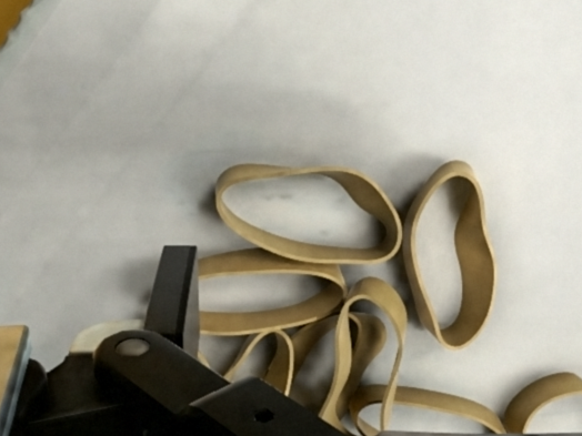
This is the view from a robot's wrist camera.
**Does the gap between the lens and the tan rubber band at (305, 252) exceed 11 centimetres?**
yes

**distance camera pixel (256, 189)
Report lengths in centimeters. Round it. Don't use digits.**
twenty-two centimetres

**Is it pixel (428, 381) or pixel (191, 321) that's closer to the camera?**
pixel (191, 321)

